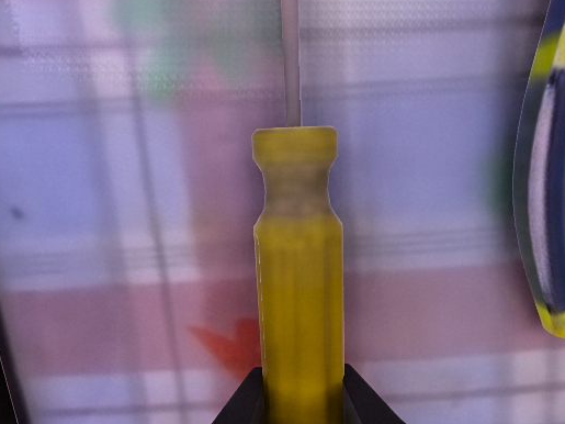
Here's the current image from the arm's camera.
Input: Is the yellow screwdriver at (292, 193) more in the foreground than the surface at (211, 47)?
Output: Yes
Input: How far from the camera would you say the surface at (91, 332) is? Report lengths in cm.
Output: 12.0
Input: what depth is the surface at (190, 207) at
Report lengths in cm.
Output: 11.3
